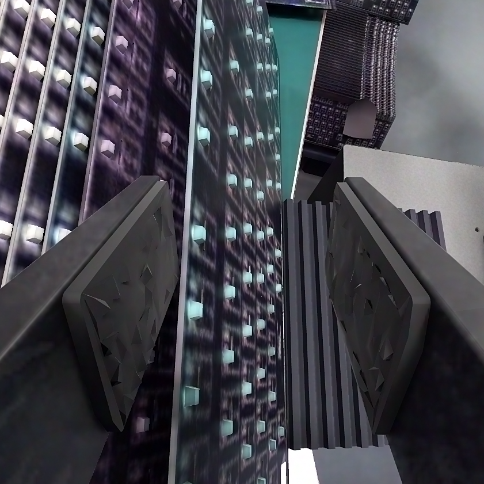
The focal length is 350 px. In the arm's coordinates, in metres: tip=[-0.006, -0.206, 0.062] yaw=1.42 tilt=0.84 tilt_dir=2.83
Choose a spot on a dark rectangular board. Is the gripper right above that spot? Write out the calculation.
Dark rectangular board: pixel (239, 109)
Going straight down, the gripper lands at: (234, 273)
Error right in the image ≈ 0.001 m
Error up in the image ≈ 0.067 m
Image right, in the arm's axes = (cos(yaw), sin(yaw)) = (cos(1.42), sin(1.42)) = (0.150, 0.989)
Image up, in the arm's axes = (-sin(yaw), cos(yaw)) = (-0.989, 0.150)
Move = error right * image right + error up * image up = 0.001 * (0.150, 0.989) + 0.067 * (-0.989, 0.150) = (-0.066, 0.011) m
Target = tip + move = (-0.006, -0.206) + (-0.066, 0.011) = (-0.072, -0.195) m
Distance to move = sqrt((-0.066)^2 + 0.011^2) = 0.067 m
Lined up (within 0.02 m)? 0.067 >= 0.02, so no
